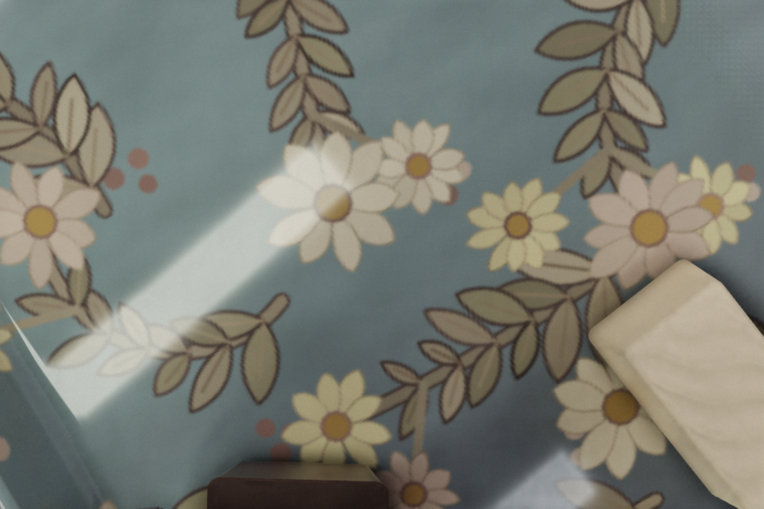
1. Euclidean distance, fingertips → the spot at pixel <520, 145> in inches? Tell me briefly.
My estimate: 2.5 inches.
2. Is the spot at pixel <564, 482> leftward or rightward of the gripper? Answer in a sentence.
Pretty sure it's right.
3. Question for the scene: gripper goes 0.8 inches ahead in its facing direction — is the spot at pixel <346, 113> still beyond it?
Yes
